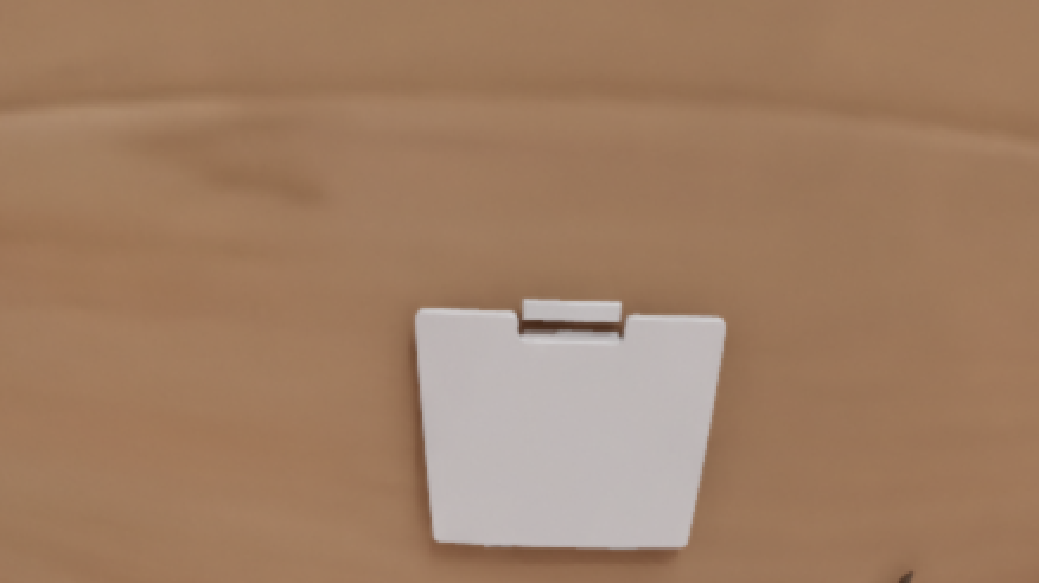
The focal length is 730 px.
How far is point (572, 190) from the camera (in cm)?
12.6
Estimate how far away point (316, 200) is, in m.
0.13
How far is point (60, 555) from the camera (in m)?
0.17
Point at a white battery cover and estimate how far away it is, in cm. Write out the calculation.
Position in the image: (589, 404)
Endpoints: (422, 426), (708, 434)
Apparent size = √((708 − 422)² + (434 − 426)²) = 286 px
Actual size ≈ 5.9 cm
Distance = focal length × actual size ÷ apparent size = 730 × 5.9 ÷ 286 = 15.1 cm
